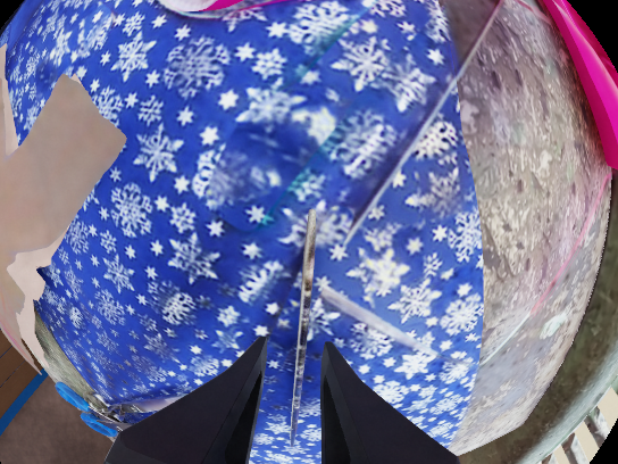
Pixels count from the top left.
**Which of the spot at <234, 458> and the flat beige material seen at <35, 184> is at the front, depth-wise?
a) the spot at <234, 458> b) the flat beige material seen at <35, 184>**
a) the spot at <234, 458>

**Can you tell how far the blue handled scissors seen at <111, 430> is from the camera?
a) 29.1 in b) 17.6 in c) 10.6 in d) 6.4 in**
d) 6.4 in

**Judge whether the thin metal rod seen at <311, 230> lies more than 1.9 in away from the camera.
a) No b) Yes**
b) Yes

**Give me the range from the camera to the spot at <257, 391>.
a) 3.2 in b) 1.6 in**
a) 3.2 in

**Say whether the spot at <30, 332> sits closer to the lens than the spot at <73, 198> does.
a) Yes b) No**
b) No

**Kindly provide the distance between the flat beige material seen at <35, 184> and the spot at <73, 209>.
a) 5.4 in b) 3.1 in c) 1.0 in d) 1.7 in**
d) 1.7 in

